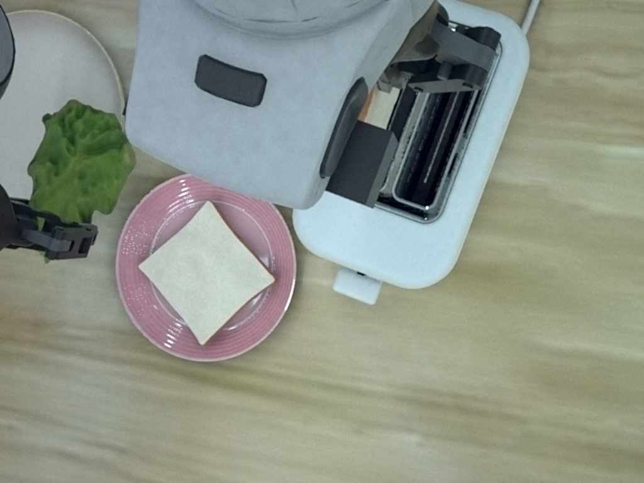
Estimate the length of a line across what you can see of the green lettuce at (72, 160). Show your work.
Physical size ≈ 9.6 cm
Edge pixels: (37, 148), (126, 180)
Size in the image = √((126 - 37)² + (180 - 148)²) = 95 px
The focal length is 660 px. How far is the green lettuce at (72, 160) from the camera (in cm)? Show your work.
Distance = focal length × physical size / size in the image = 660 × 9.6 / 95 = 66.7 cm
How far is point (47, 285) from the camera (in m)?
0.73
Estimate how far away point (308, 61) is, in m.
0.18
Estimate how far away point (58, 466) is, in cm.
72.5
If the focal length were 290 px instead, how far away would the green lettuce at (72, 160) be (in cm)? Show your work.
Distance = focal length × physical size / size in the image = 290 × 9.6 / 95 = 29.3 cm
